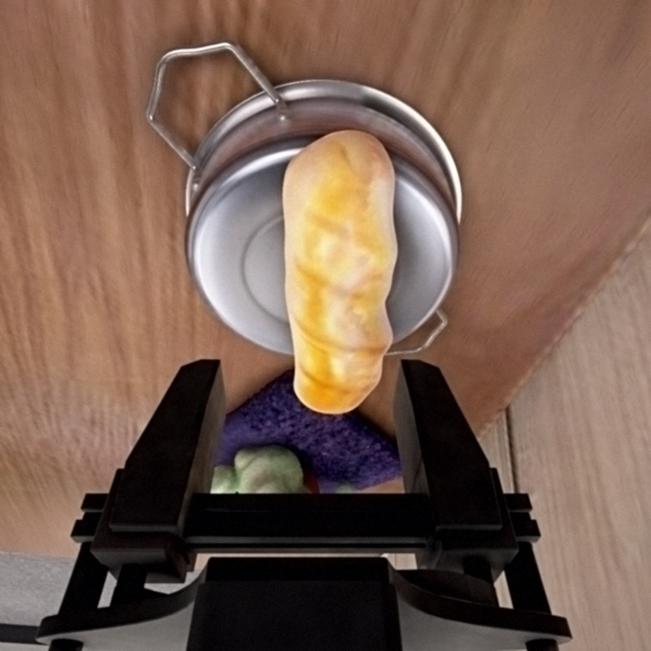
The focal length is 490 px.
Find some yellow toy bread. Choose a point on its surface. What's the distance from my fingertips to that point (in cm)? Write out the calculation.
Where the fingertips would meet: pixel (311, 373), depth ≈ 14.1 cm
Yellow toy bread: pixel (330, 229), depth ≈ 11.4 cm
Forward = object depth - fingertip depth = 11.4 - 14.1 = -2.7 cm
Right of the fingertips ≈ 0.5 cm
Down from the fingertips ≈ -3.7 cm
Straight-line distance = √(forward² + right² + down²) = √((-2.7)² + 0.5² + (-3.7)²) = 4.6 cm
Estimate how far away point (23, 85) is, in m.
0.148
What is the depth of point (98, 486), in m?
0.327
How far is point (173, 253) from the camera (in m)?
0.192
